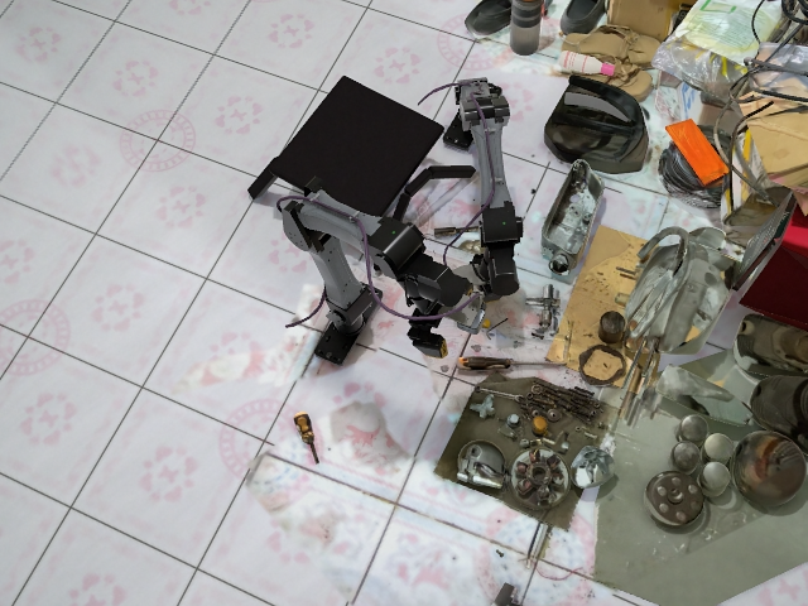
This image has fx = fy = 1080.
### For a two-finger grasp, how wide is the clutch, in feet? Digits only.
0.4

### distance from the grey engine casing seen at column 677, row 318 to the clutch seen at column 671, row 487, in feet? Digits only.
1.1

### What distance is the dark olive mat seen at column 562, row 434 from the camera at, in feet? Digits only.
7.2

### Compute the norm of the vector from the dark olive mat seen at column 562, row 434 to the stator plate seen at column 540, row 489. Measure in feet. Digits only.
0.5

